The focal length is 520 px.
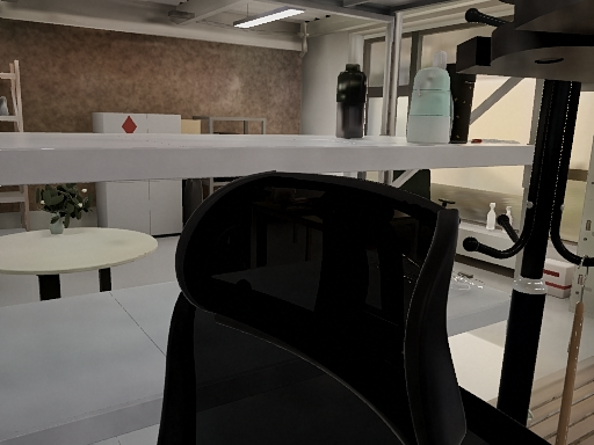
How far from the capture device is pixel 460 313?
4.430 feet

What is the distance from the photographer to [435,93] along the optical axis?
1.217m

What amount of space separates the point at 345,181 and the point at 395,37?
4.898ft

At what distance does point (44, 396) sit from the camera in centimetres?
89.8

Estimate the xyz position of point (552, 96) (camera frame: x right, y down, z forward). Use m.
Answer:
(0.363, -0.179, 0.744)

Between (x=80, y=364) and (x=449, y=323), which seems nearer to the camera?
(x=80, y=364)

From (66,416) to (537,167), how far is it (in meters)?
0.822

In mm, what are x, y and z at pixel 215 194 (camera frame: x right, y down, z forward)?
(-86, -30, 553)

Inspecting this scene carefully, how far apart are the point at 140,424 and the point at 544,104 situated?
0.818m

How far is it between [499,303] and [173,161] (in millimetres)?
1011

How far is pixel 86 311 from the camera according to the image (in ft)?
4.224

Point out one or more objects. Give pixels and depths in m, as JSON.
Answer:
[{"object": "pale green white bottle", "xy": [427, 99], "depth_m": 1.222}, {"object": "light brown clothes hanger", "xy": [573, 344], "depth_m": 0.733}, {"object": "dark bottle", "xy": [354, 109], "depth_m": 1.465}, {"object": "white cord coil", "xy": [458, 284], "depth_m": 1.507}]

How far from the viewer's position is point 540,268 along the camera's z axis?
791 millimetres

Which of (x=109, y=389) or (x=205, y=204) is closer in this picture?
(x=205, y=204)

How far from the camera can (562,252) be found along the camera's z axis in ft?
2.533

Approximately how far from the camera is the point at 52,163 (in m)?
0.750

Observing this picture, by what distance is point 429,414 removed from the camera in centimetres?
31.2

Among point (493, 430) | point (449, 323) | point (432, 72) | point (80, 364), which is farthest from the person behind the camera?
point (449, 323)
